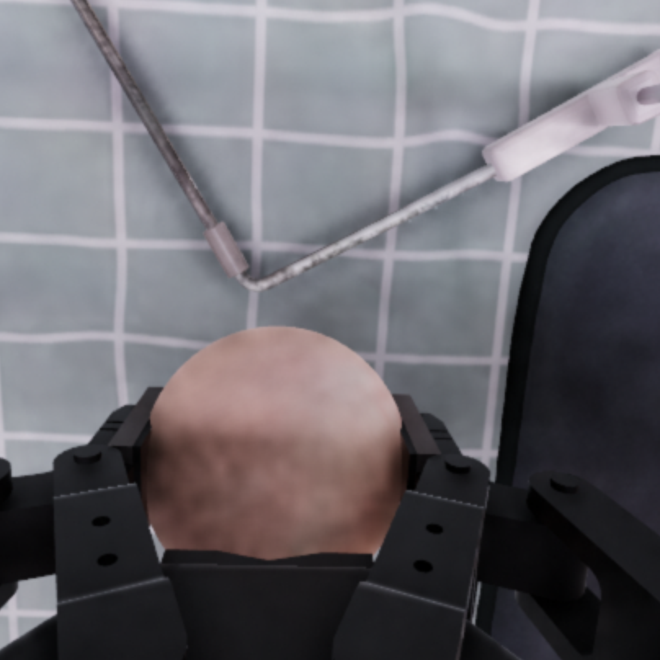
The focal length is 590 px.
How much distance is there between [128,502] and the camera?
8.9 centimetres

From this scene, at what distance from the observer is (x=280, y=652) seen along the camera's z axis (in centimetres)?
7.1

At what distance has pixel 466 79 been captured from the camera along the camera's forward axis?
195 millimetres

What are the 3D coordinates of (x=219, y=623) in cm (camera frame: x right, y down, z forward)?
(-1.4, 3.6, 7.5)

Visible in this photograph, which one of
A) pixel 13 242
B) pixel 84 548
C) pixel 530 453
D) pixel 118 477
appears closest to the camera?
pixel 84 548

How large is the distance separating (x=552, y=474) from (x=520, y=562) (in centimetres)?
1.7

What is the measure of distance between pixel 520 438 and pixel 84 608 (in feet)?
0.634

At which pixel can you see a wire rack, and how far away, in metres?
(647, 85), 0.155 metres

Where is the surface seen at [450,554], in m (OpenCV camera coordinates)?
(0.016, 0.030, 0.081)

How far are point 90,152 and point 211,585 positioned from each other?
0.529 feet

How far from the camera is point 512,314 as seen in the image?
219 mm

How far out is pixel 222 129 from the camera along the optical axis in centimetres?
19.6

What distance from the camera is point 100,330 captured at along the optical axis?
0.212 m

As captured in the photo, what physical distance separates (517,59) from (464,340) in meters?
0.098

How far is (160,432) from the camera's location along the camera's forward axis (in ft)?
0.405

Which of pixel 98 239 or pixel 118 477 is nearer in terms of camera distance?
pixel 118 477

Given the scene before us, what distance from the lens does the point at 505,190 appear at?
0.206m
